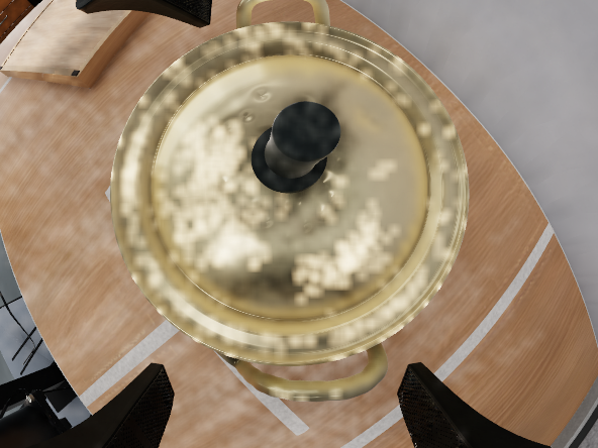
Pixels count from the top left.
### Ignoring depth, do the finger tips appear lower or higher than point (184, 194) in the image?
lower

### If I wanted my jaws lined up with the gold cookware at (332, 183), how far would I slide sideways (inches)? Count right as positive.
0.7

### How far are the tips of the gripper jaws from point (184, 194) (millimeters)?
89

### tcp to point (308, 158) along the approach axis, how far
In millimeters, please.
12

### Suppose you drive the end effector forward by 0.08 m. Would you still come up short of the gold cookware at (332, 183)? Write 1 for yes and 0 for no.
0

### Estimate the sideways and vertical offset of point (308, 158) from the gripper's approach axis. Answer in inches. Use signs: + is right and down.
(0.3, -3.4)

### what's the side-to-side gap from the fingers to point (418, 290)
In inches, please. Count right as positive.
2.2

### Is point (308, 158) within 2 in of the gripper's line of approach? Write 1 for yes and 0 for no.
0

